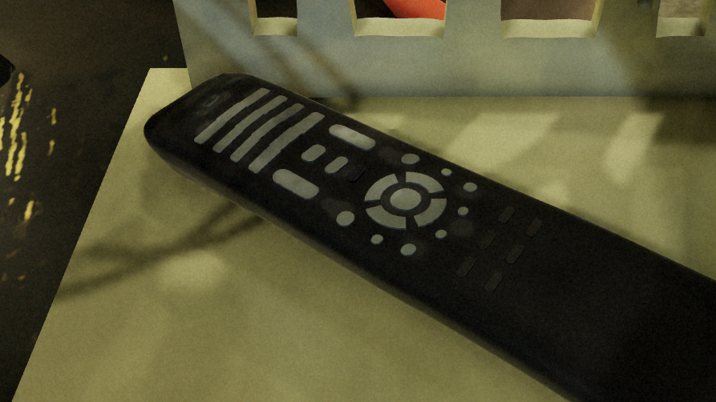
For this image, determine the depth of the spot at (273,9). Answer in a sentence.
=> The estimated depth of the spot at (273,9) from the camera is 0.587 m.
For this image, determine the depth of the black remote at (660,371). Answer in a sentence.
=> The estimated depth of the black remote at (660,371) from the camera is 0.238 m.
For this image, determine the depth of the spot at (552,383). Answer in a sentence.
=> The estimated depth of the spot at (552,383) from the camera is 0.244 m.
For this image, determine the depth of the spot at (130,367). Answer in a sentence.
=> The estimated depth of the spot at (130,367) from the camera is 0.280 m.
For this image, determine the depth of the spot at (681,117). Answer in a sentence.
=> The estimated depth of the spot at (681,117) from the camera is 0.348 m.
